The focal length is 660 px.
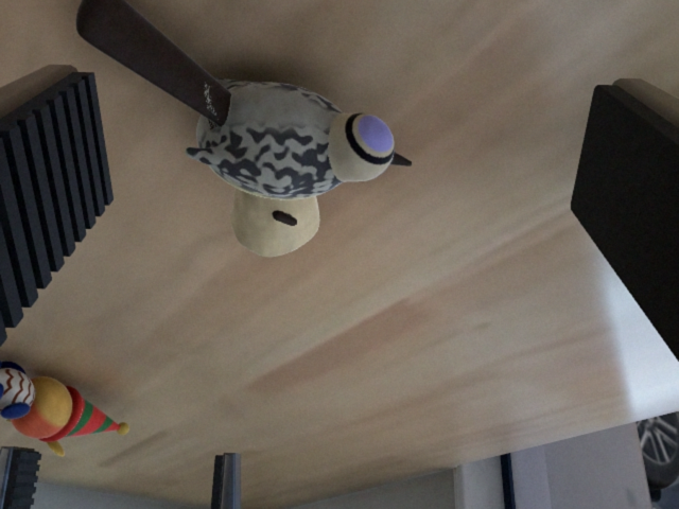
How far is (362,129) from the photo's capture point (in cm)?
15.0

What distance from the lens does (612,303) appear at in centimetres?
26.7

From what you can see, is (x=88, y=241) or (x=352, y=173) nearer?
(x=352, y=173)

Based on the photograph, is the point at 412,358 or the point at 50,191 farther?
the point at 412,358

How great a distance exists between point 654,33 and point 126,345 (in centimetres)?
26.2

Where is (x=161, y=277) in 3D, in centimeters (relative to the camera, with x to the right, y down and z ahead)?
(-7.0, 0.9, 26.2)

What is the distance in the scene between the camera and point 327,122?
153mm

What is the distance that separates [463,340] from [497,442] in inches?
6.63

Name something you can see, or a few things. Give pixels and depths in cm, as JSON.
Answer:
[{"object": "elf figurine", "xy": [49, 400], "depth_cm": 34.6}]

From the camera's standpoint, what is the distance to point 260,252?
18.2 cm

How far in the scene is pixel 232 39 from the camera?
0.16m

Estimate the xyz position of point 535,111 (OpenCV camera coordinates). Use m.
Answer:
(0.052, -0.038, 0.176)

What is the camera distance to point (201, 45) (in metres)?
0.16

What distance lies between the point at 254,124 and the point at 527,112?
2.94 inches

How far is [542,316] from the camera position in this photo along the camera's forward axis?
0.28 meters

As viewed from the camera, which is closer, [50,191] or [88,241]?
[50,191]

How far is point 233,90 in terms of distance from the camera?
157mm

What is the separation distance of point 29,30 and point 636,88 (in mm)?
137
